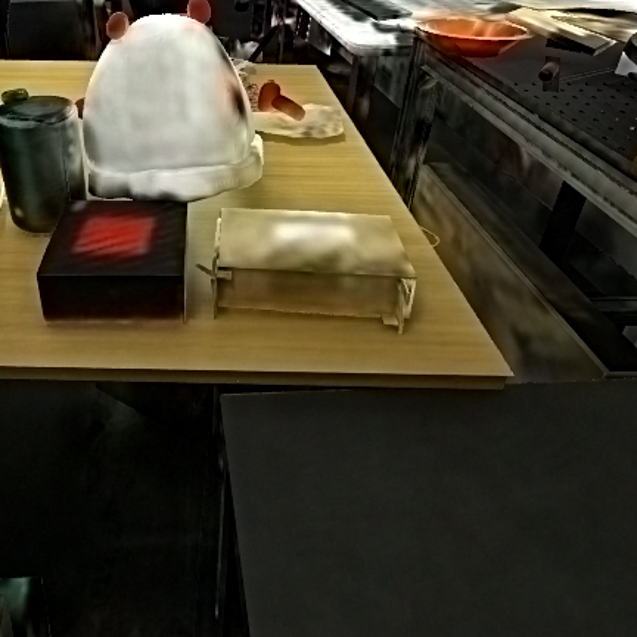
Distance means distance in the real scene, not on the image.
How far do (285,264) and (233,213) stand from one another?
85mm

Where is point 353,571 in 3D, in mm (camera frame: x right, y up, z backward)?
(8, -127, -377)

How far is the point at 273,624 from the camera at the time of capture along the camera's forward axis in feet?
1.143

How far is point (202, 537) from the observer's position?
1.118 metres

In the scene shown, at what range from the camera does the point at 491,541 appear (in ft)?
1.341

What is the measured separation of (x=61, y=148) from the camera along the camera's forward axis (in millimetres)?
440

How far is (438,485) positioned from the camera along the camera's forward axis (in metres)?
0.427

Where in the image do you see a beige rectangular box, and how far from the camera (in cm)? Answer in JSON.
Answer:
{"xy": [373, 251], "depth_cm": 48.4}

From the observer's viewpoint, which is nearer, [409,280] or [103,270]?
[103,270]

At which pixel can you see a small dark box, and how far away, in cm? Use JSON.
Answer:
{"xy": [80, 272], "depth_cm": 39.4}

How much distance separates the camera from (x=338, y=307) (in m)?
0.480

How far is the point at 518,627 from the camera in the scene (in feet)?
1.245

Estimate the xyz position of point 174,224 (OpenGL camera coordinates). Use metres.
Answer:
(-0.130, 0.087, -0.459)

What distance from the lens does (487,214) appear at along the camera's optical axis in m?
0.823

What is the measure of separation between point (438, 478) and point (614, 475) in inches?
4.61

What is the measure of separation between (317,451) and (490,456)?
11.7 centimetres

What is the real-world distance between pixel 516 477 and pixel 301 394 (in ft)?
0.473

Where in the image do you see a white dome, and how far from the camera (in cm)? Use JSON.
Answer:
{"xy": [168, 140], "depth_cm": 45.8}

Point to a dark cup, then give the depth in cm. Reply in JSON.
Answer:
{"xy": [28, 131], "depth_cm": 40.9}
